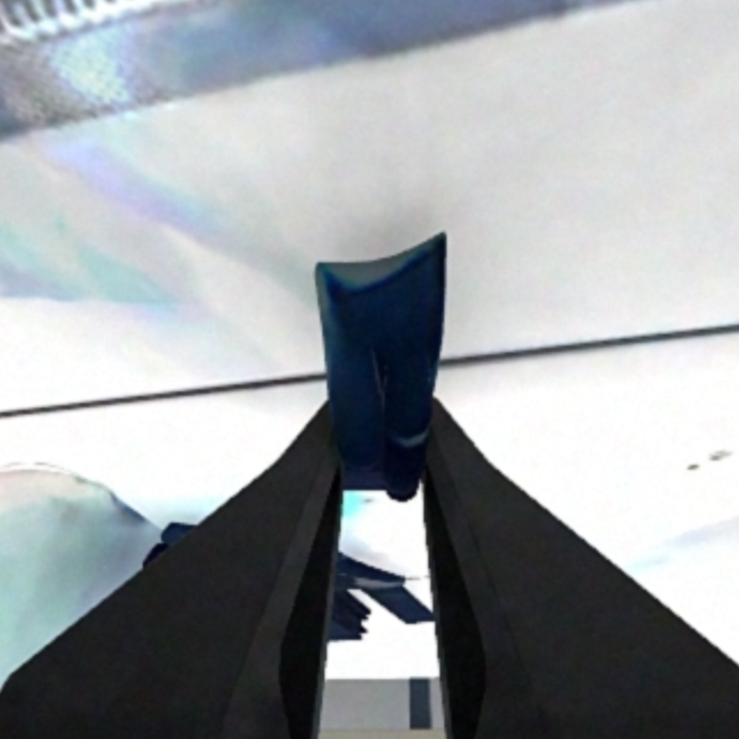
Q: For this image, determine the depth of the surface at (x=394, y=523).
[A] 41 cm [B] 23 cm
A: B
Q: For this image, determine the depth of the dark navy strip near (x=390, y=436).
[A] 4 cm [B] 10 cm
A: B
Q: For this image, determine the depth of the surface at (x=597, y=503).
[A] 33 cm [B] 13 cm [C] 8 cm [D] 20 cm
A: D
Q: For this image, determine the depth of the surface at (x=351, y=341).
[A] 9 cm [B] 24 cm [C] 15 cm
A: A
